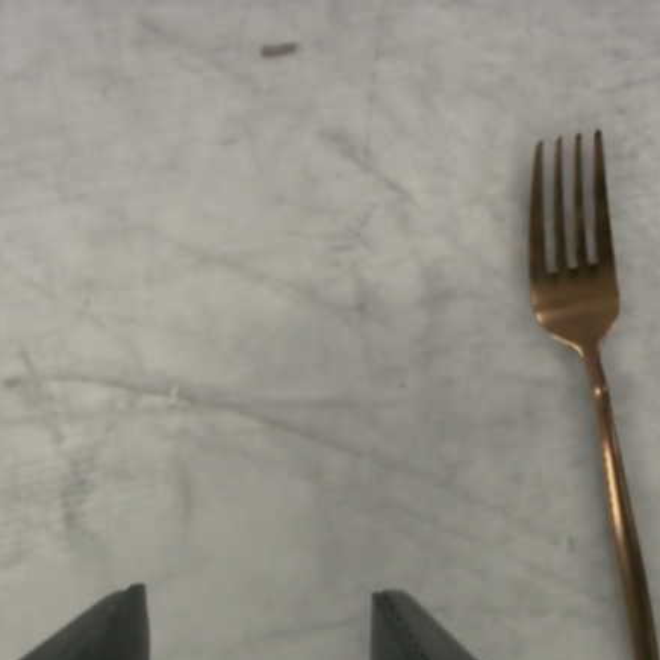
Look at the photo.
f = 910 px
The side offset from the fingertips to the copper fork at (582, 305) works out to 8.7 centimetres right.
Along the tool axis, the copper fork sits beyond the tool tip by 12.9 centimetres.
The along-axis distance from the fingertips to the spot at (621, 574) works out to 7.6 centimetres.
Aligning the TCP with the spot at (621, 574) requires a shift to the right.
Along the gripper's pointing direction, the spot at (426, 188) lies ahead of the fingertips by 15.2 centimetres.
